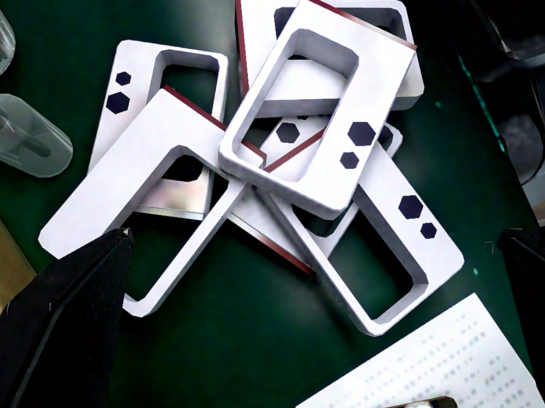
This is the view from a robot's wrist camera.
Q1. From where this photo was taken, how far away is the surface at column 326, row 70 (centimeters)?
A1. About 22.8 cm

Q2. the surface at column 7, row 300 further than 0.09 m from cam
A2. Yep

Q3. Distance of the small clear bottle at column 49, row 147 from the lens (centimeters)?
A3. About 21.7 cm

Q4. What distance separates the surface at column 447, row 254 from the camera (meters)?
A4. About 0.215 m

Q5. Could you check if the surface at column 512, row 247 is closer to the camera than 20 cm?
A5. Yep

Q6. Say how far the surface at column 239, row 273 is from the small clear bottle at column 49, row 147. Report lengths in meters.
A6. About 0.122 m

